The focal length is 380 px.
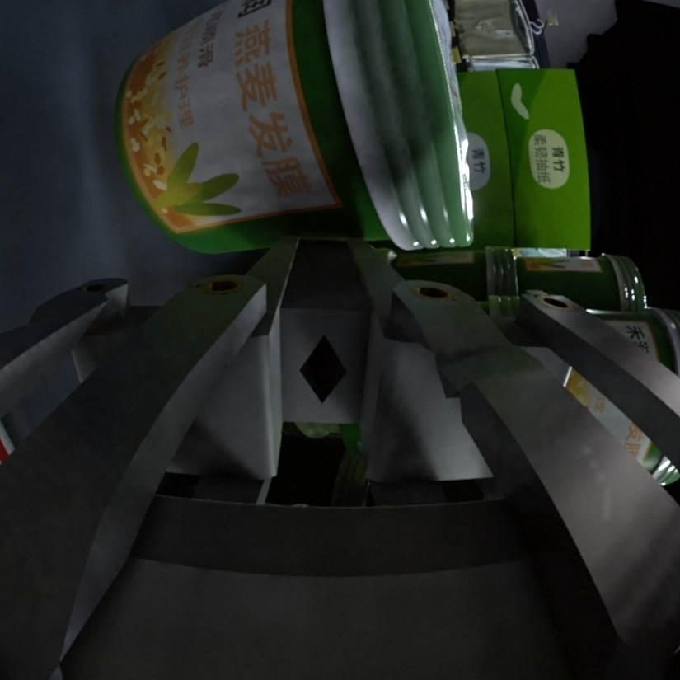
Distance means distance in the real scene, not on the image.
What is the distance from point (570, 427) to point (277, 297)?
4.5 cm

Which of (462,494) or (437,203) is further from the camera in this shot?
(462,494)

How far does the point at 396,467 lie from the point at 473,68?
6.073 ft

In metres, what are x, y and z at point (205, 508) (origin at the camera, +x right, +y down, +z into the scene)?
(-0.008, 0.011, 0.021)

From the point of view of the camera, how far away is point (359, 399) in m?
0.063

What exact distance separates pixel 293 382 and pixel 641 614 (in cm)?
5.6

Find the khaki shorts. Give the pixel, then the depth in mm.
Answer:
(485, 35), 1165 mm

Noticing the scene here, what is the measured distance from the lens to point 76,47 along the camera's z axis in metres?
0.111

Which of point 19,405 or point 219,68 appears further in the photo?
point 19,405

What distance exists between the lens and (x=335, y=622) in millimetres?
15

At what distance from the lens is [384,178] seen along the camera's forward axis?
0.239ft

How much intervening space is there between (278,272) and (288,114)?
0.035 metres

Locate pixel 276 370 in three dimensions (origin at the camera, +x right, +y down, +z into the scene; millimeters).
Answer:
(-9, 4, 54)

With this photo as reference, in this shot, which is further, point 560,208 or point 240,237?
point 560,208

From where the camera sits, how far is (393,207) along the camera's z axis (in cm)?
8.0

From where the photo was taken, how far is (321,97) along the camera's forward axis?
65 mm

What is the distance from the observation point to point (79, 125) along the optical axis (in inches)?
4.96

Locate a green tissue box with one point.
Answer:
[534, 152]

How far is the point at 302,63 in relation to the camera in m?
0.062
